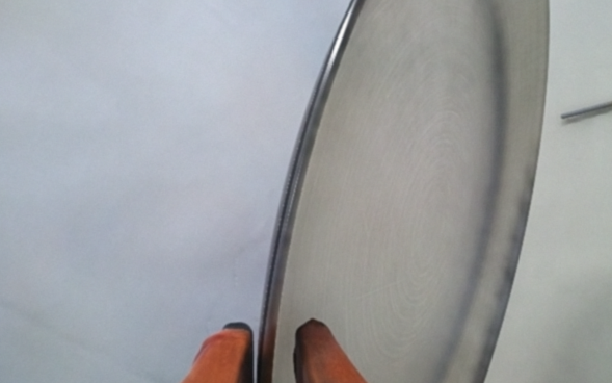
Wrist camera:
- I'd like to know the distance between point (548, 9) and point (417, 269). Give it in centimeters.
- 14.7 cm
- What's the spatial distance between point (437, 245) and point (375, 276)? Give it in centimeters.
- 6.2 cm
- how far away is point (375, 276) from the camera in this shot
Give it in centimeters.
- 16.9 cm
- How far away from the viewer does point (190, 380) sit? Give it in centimeters.
- 8.7 cm
- what depth is point (384, 236) at
Give it in centimeters.
- 16.9 cm
